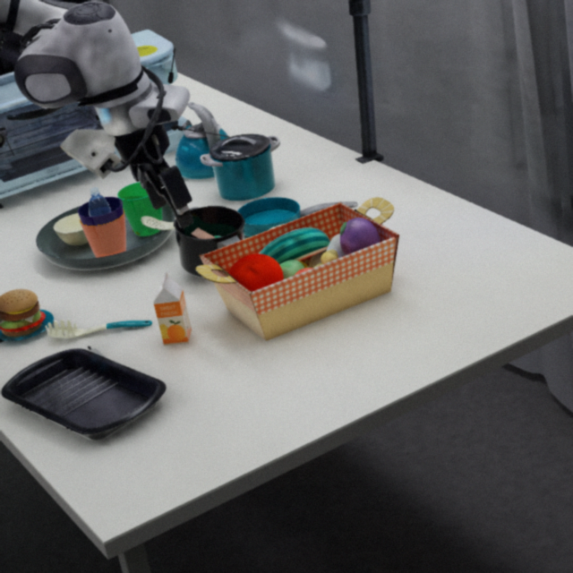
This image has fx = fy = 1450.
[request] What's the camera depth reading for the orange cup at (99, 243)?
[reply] roughly 2.47 metres
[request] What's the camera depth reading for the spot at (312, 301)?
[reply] roughly 2.18 metres
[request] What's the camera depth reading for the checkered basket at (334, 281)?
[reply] roughly 2.18 metres
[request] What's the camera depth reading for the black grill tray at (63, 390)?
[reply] roughly 2.14 metres
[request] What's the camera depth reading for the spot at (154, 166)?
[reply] roughly 2.08 metres
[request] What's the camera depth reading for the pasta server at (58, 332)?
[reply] roughly 2.27 metres
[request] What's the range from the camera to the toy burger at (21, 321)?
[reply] roughly 2.30 metres
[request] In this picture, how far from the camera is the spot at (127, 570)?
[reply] roughly 1.90 metres
